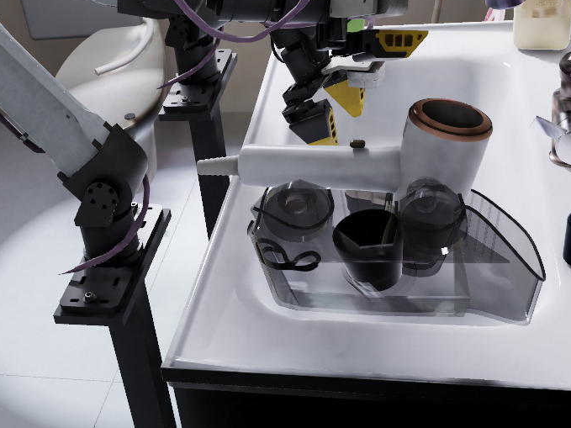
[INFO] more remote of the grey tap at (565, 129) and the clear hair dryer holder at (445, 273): The grey tap.
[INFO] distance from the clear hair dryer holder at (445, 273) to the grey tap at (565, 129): 30 cm.
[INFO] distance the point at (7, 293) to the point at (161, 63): 76 cm.
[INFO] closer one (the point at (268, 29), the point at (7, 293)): The point at (268, 29).
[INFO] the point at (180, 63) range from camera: 135 cm.
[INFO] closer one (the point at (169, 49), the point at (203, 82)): The point at (203, 82).
